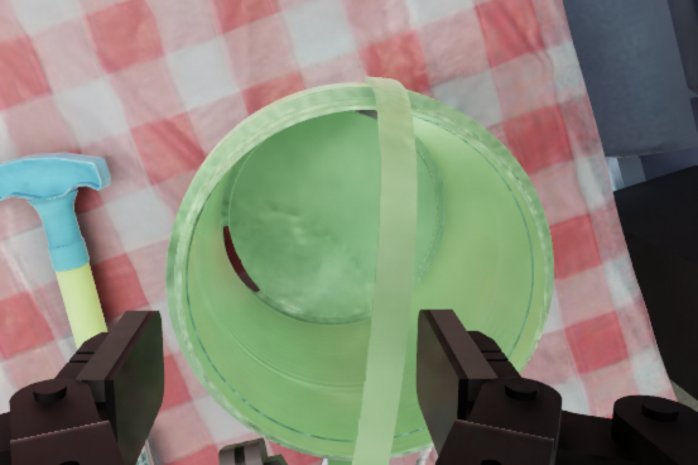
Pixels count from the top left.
What's the sideways correction so the jaws line up with the light green bucket seen at (x=313, y=166)?
=> right by 0.9 cm
Lateral shift needed to align the end effector with the toy water gun seen at (x=35, y=176)?
=> left by 13.0 cm
Find which of pixel (x=388, y=125) and pixel (x=58, y=206) is closer to the robot's fingertips.
=> pixel (x=388, y=125)
Pixel (x=446, y=230), relative to the gripper: left side or right side?
=> right
What is the projected distance from the fingertips to the light green bucket seen at (x=313, y=166) along the approach direction?
=> 21.4 cm
find the forward offset of the toy water gun seen at (x=35, y=176) from the fingertips along the tool axis
=> 19.5 cm
40 cm forward along the gripper axis — would that still leave it short of pixel (x=446, y=230)? True or false?
=> false
